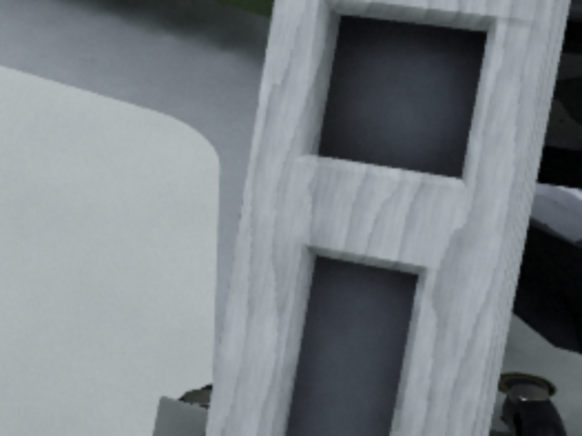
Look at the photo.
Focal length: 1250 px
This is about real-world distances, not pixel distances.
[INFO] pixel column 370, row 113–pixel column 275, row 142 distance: 0.6 in.
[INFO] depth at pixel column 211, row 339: 23.9 in.
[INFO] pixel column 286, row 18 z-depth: 7.7 in.
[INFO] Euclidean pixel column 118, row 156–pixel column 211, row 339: 6.0 in.
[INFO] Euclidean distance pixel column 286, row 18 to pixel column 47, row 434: 14.2 in.
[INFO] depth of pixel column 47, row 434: 20.4 in.
